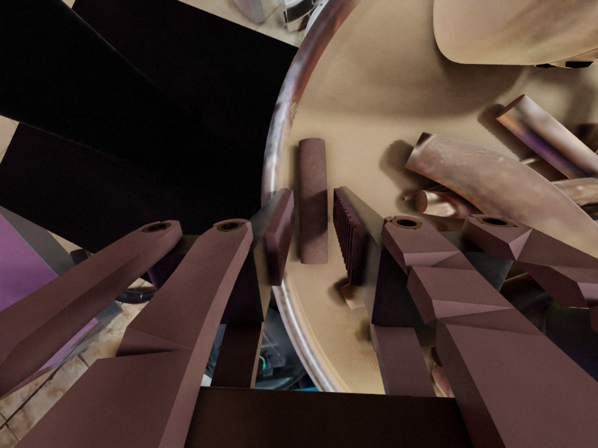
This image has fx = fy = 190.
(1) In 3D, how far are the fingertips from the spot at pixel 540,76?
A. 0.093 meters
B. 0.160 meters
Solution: B.
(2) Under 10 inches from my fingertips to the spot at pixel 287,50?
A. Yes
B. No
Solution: B.
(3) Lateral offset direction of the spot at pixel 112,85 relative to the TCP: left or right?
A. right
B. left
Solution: B.
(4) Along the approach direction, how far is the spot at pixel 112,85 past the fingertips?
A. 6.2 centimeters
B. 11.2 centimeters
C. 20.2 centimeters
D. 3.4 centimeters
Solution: C.
